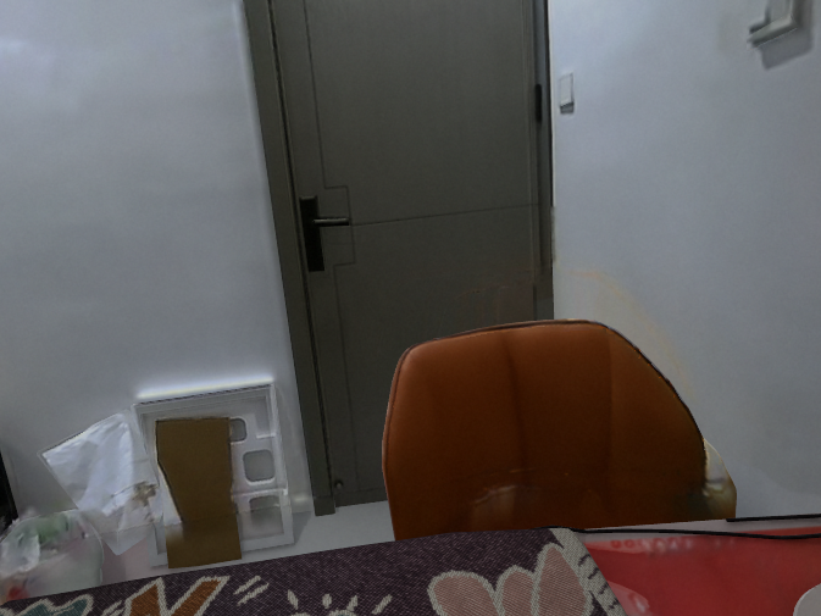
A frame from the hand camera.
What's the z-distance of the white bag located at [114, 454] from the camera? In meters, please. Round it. I'd say 1.5 m.
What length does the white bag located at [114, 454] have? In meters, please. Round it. 0.4 m or so.
